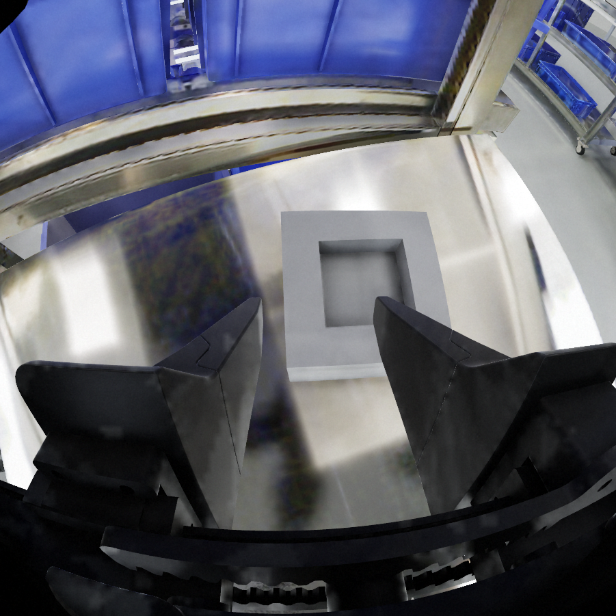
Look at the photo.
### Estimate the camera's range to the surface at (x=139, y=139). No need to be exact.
27 cm

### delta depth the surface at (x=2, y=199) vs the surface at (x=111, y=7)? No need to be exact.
7 cm

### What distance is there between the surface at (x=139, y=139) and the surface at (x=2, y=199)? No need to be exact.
17 cm

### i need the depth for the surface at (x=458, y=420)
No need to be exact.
6 cm

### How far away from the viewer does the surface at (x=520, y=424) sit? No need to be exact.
5 cm

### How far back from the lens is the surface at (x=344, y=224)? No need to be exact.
18 cm

